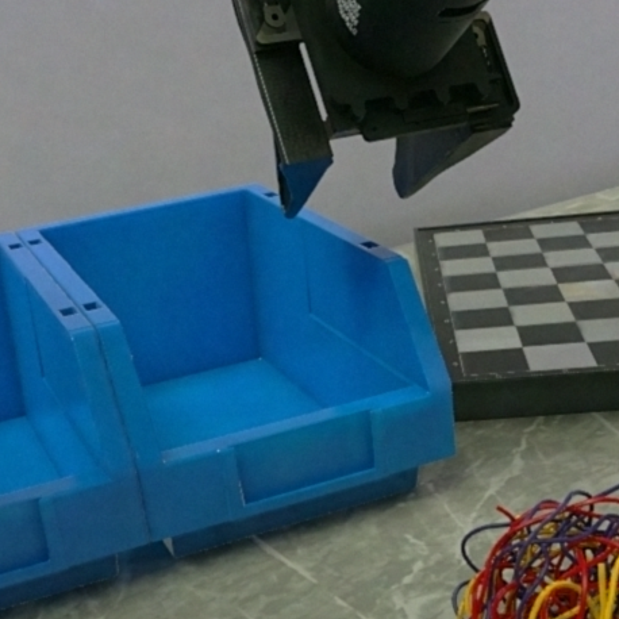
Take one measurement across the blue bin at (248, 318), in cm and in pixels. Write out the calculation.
Physical size ~ 15.1 cm
Opposite edges: (112, 389), (421, 298)
Size in pixels = sqrt((421 - 112)**2 + (389 - 298)**2) = 322 px
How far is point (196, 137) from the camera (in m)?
0.89
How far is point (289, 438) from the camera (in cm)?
53.6
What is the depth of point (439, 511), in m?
0.57
